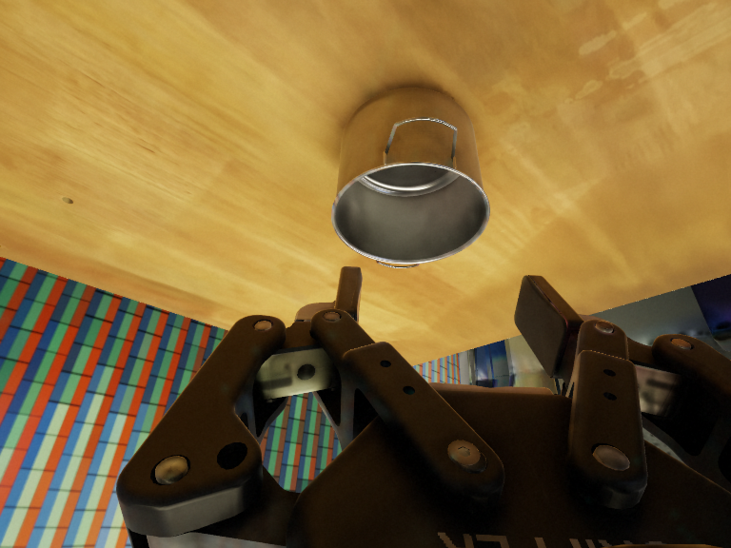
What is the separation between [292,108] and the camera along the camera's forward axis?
0.267m

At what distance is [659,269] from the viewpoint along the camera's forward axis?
16.29 inches

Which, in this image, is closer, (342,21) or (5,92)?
(342,21)

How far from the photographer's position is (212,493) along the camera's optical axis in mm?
67

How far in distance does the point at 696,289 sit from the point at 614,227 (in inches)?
45.90

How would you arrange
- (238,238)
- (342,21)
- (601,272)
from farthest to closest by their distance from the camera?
1. (601,272)
2. (238,238)
3. (342,21)

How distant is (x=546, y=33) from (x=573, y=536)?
0.239 meters

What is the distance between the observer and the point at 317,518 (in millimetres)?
66

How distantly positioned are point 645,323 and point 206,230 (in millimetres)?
1547

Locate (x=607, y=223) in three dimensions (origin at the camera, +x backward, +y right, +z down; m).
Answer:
(-0.355, 0.206, -0.043)

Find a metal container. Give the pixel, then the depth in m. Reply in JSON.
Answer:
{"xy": [417, 164], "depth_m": 0.213}

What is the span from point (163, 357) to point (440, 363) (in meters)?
0.763

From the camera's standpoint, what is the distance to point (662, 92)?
0.817ft

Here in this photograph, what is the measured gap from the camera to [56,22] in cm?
22.5

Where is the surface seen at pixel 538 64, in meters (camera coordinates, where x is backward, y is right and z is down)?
(-0.236, 0.098, -0.119)

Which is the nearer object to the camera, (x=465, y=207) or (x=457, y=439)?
(x=457, y=439)

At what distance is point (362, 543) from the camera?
2.45 inches

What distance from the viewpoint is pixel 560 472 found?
0.250 feet
